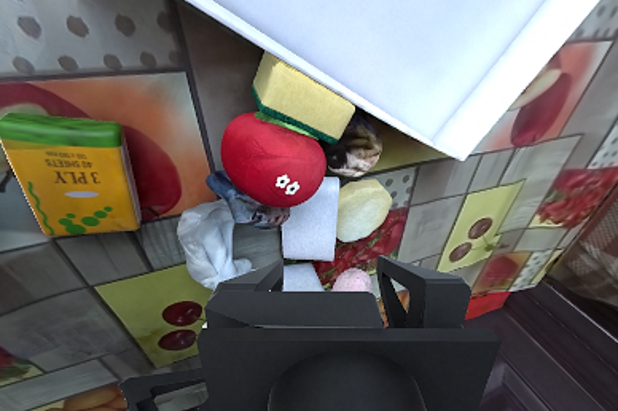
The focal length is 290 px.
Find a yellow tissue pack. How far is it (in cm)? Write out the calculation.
Pixel: (66, 198)
Opposite edges: (64, 118), (73, 233)
Apparent size = sqrt((73 - 64)^2 + (233 - 118)^2) = 115 px
Real size: about 7.4 cm
Distance = focal length * real size / apparent size = 290 * 7.4 / 115 = 18.7 cm
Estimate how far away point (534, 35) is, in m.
0.233
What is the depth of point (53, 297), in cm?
24.0
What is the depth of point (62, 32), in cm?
14.8
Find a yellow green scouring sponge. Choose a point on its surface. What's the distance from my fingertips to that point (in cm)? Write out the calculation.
Where the fingertips would meet: at (330, 265), depth: about 20.2 cm
Yellow green scouring sponge: at (274, 94), depth: about 16.2 cm
Forward = object depth - fingertip depth = 16.2 - 20.2 = -4.0 cm
Right of the fingertips: about -3.4 cm
Down from the fingertips: about -10.2 cm
Total distance = sqrt(forward^2 + right^2 + down^2) = sqrt((-4.0)^2 + (-3.4)^2 + (-10.2)^2) = 11.5 cm
